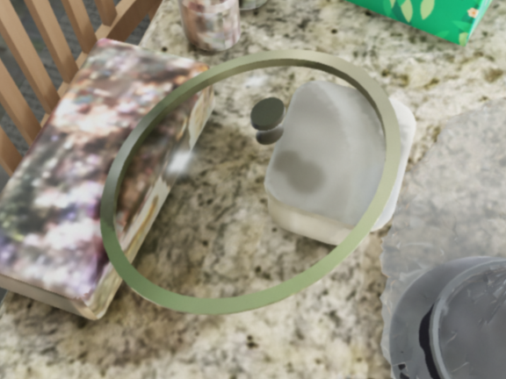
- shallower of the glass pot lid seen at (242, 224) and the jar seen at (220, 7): glass pot lid
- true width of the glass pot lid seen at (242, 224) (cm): 21
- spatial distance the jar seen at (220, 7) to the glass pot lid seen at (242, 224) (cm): 20
